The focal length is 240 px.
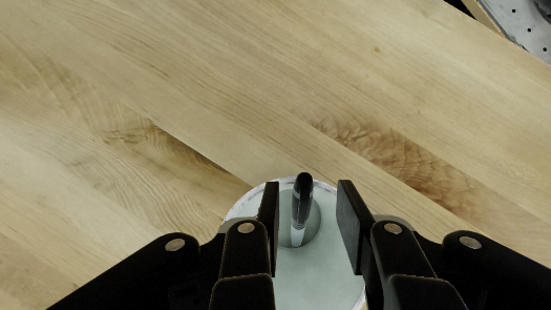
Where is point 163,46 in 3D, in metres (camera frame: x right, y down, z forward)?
(-0.117, -0.115, 0.254)

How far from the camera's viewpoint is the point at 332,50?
243 mm

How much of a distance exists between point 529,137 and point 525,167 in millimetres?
32

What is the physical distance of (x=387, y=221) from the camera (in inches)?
2.81

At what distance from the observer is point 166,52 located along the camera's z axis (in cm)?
25.3

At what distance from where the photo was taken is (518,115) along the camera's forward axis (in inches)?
9.01

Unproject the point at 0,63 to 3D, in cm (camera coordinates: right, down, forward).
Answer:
(-28.5, -9.6, 26.3)

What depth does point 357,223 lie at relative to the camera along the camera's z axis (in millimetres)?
79

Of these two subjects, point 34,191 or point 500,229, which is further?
point 34,191

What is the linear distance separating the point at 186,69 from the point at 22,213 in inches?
8.49

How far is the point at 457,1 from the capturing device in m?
1.01

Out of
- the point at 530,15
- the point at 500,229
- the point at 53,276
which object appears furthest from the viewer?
the point at 530,15

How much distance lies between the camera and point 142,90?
9.96 inches

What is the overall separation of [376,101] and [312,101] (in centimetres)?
6.7

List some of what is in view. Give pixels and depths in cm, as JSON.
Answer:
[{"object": "black white stick", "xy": [298, 230], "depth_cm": 17.0}]

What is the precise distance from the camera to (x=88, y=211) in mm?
251

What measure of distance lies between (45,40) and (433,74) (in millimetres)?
412

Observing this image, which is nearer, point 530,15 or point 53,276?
point 53,276
